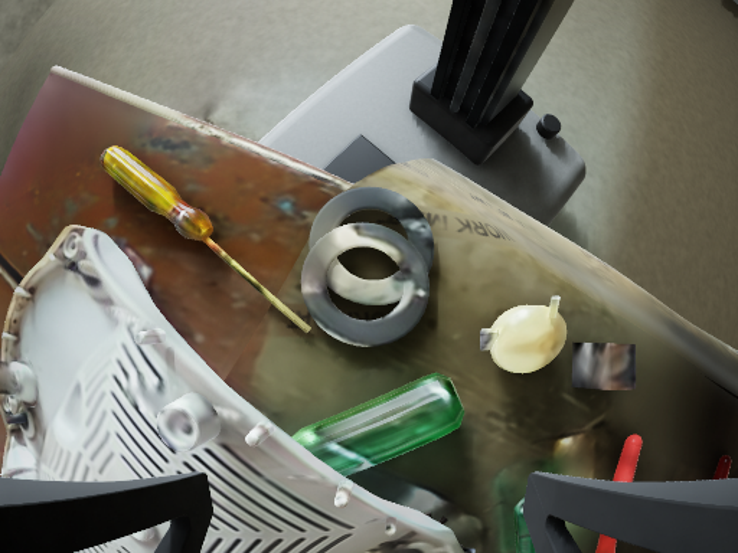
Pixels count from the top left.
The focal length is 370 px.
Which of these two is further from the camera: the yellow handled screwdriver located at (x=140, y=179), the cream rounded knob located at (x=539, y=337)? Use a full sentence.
Of the yellow handled screwdriver located at (x=140, y=179) and the cream rounded knob located at (x=539, y=337), the more remote from the camera is the yellow handled screwdriver.
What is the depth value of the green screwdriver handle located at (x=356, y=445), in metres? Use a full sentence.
The green screwdriver handle located at (x=356, y=445) lies at roughly 0.157m from the camera.
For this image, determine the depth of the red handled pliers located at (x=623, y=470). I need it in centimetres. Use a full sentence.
The red handled pliers located at (x=623, y=470) lies at roughly 17.0cm from the camera.
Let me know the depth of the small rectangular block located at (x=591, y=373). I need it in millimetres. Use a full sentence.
The small rectangular block located at (x=591, y=373) lies at roughly 169mm from the camera.
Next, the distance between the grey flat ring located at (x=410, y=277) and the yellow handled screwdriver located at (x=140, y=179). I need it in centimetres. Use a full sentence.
The direct distance between the grey flat ring located at (x=410, y=277) and the yellow handled screwdriver located at (x=140, y=179) works out to 17.2cm.
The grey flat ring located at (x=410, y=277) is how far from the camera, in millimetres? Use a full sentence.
From the lens, the grey flat ring located at (x=410, y=277) is about 190mm away.
